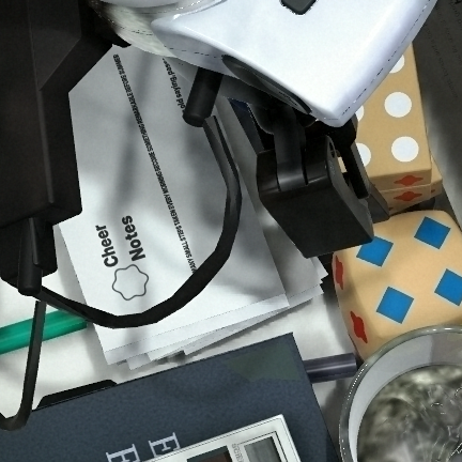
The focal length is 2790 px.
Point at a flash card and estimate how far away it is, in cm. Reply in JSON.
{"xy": [117, 357], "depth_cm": 111.0}
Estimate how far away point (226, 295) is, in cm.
111.9
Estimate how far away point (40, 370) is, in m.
1.139
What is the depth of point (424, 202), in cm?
113.8
